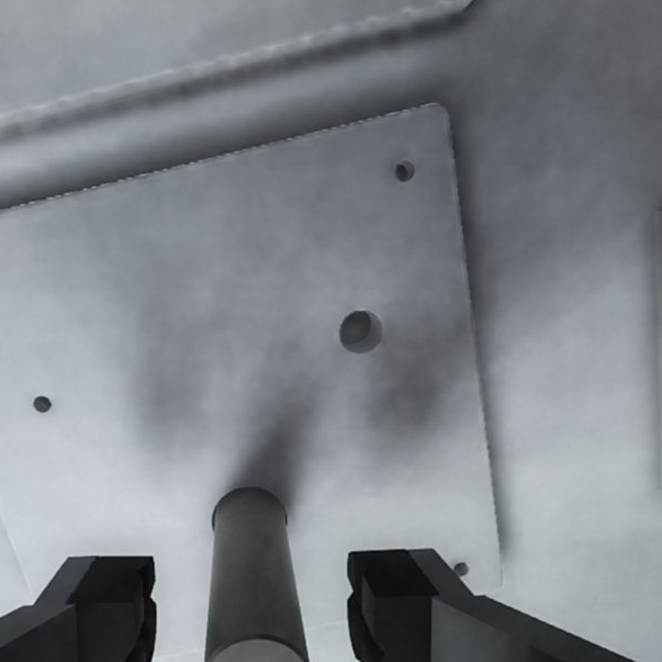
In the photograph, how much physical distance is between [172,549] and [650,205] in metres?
0.128

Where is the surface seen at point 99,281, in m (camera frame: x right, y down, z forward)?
(-0.047, -0.010, 0.090)

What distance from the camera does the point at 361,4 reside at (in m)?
0.092

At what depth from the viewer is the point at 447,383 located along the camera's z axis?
10.9 cm

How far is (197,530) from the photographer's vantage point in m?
0.103

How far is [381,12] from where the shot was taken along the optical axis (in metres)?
0.093

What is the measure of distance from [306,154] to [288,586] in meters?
0.078

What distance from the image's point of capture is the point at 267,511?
0.098 meters

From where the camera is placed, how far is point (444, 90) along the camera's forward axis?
0.106 m

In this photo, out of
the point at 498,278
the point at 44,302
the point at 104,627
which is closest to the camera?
the point at 104,627

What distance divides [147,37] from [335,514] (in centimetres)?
10.3

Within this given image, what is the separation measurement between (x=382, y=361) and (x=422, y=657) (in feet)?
0.175

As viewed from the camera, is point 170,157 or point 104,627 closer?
point 104,627

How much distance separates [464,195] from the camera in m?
0.110

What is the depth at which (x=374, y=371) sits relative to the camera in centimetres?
10.5

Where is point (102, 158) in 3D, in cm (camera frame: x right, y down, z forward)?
(-4.8, -3.5, 9.4)
